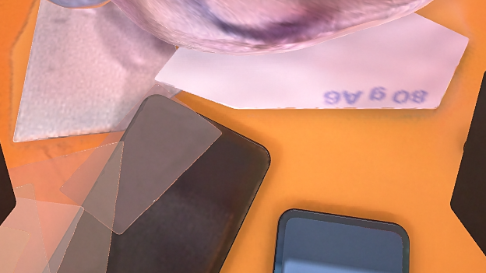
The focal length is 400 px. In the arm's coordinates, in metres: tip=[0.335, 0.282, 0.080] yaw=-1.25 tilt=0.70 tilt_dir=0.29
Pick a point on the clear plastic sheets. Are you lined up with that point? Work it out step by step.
Clear plastic sheets: pixel (57, 235)
Where the gripper would land, going straight down: (230, 187)
Gap right in the picture ≈ -0.083 m
Gap up in the picture ≈ -0.023 m
Picture right, in the arm's axes = (cos(yaw), sin(yaw)) = (cos(-1.25), sin(-1.25)) = (0.315, -0.949)
Picture up, in the arm's axes = (-sin(yaw), cos(yaw)) = (0.949, 0.315)
Move = gap right × picture right + gap up × picture up = -0.083 × (0.315, -0.949) + (-0.023) × (0.949, 0.315) = (-0.048, 0.072) m
Target = tip + move = (0.335, 0.282) + (-0.048, 0.072) = (0.287, 0.354) m
Distance to move = √((-0.048)² + 0.072²) = 0.087 m
Lined up (within 0.02 m)? 0.087 ≥ 0.02, so no
